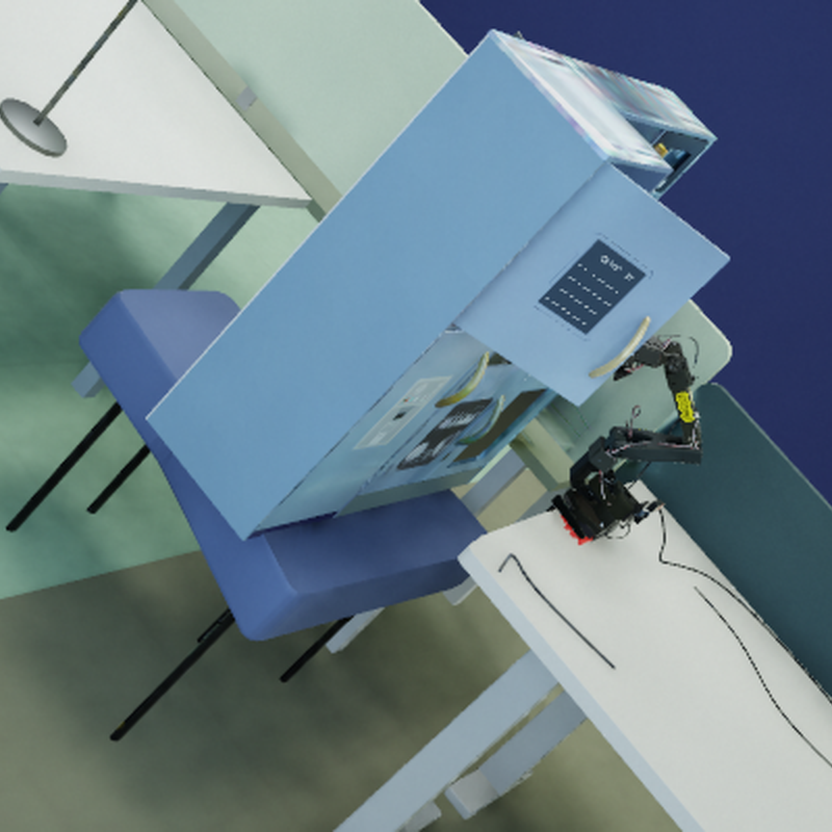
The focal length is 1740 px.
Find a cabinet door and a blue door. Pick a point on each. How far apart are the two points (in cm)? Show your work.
Cabinet door: pixel (581, 327), depth: about 242.4 cm
Blue door: pixel (458, 365), depth: about 256.0 cm
Gap in the image plane: about 17.7 cm
Depth gap = 256.0 - 242.4 = 13.6 cm
Distance = sqrt(gap in the image plane^2 + depth gap^2) = sqrt(17.7^2 + 13.6^2) = 22.3 cm
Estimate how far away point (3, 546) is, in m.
2.961
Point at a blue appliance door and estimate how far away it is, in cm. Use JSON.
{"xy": [437, 444], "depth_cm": 285.3}
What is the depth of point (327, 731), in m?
3.256
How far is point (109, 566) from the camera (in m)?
3.138
